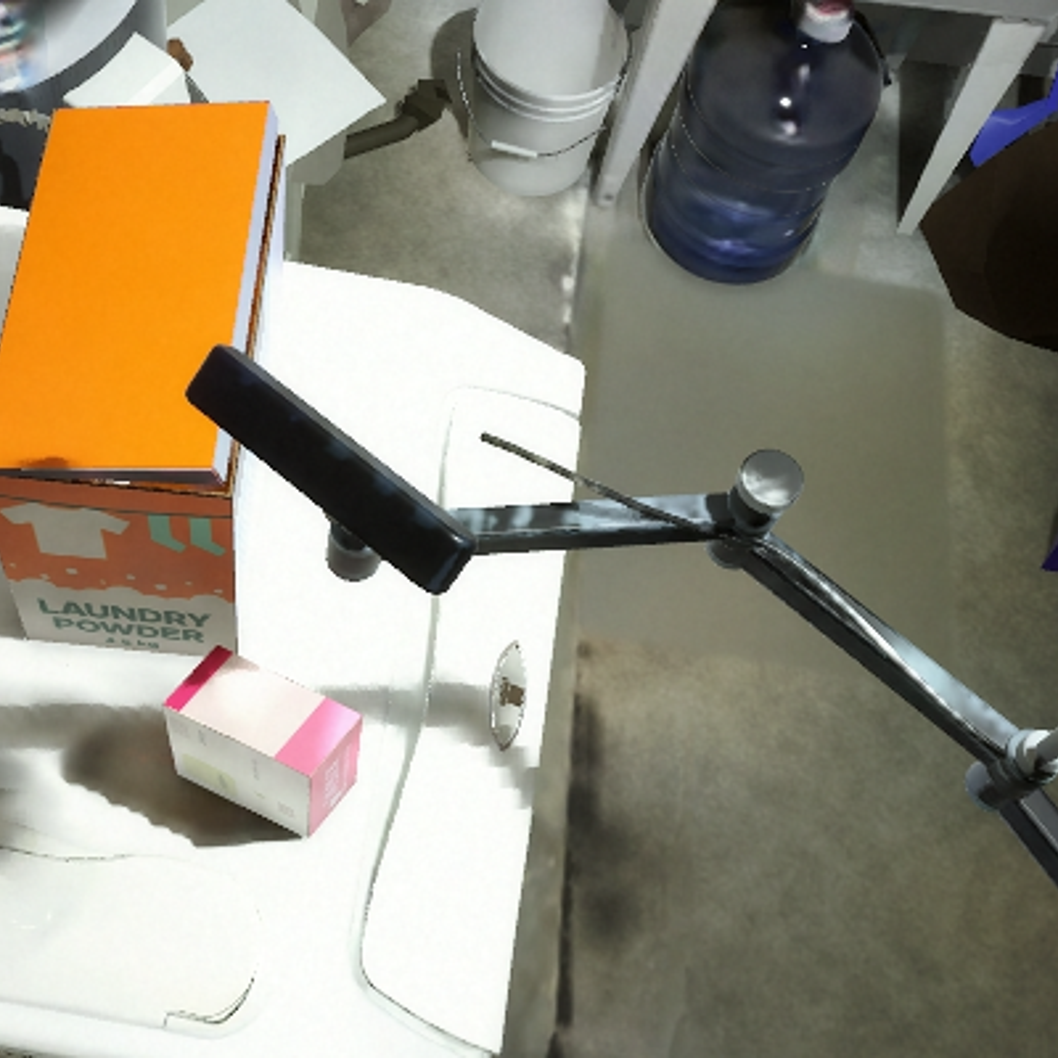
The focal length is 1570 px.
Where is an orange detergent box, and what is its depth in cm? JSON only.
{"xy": [56, 450], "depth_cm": 93.8}
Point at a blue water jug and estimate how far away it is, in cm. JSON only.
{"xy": [755, 152], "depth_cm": 223.4}
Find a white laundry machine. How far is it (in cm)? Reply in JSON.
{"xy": [461, 979], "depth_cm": 116.4}
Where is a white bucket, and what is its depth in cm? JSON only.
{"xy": [535, 122], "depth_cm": 239.0}
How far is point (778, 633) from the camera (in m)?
2.263
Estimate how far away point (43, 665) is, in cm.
117.5
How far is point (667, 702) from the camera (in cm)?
220.1
